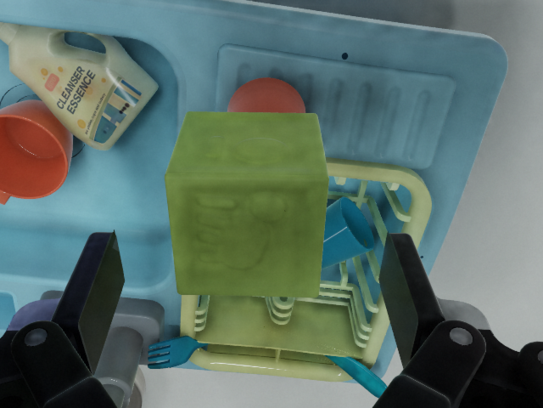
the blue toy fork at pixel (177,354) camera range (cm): 35.1
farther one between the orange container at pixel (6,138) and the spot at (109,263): orange container at pixel (6,138)
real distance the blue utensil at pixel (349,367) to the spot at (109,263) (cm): 25.9
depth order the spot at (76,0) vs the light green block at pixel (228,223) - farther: spot at (76,0)
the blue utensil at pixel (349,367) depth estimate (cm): 36.6
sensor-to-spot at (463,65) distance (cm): 25.5
